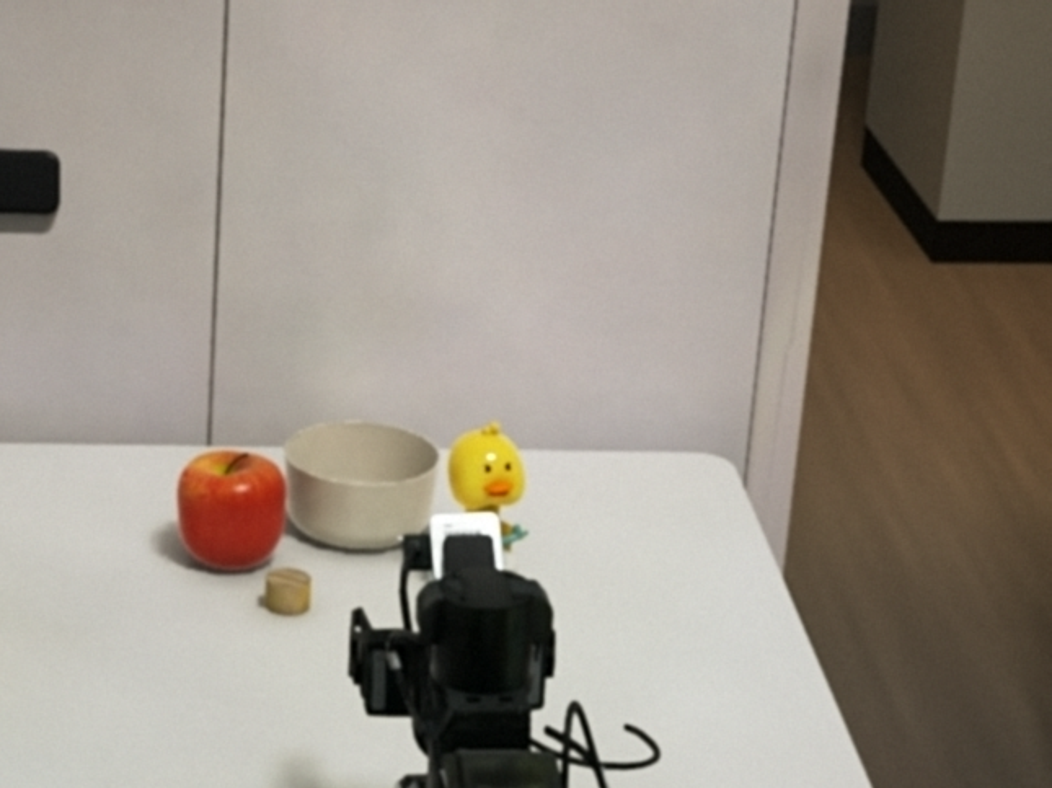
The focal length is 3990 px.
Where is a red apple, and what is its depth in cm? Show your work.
Pixel: (229, 534)
Edges: (231, 450), (231, 569)
Span in pixels = 569 − 450 = 119 px
Physical span ≈ 8.5 cm
Distance = focal length × physical span / span in pixels = 3990 × 8.5 / 119 = 285.0 cm
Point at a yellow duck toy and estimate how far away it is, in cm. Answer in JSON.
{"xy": [490, 486], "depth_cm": 268.0}
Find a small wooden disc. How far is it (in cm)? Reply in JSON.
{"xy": [287, 586], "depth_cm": 268.4}
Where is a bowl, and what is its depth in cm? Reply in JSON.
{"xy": [385, 475], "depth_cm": 286.4}
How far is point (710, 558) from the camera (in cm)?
281.7
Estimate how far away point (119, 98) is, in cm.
281.4
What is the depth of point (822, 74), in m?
2.891
